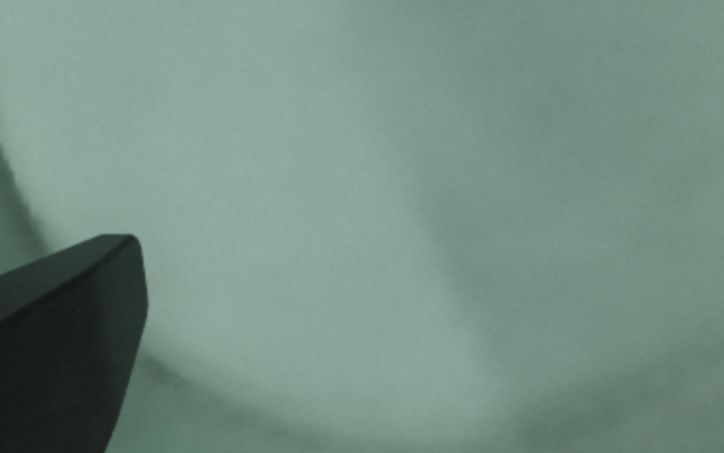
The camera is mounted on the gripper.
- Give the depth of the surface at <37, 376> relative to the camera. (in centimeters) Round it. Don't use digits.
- Seven centimetres
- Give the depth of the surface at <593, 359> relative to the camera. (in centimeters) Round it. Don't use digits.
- Fifteen centimetres
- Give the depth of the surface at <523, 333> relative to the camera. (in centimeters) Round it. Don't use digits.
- Fifteen centimetres
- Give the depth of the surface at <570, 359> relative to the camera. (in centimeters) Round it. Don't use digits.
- Fifteen centimetres
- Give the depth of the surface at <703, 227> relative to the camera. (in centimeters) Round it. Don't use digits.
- Fourteen centimetres
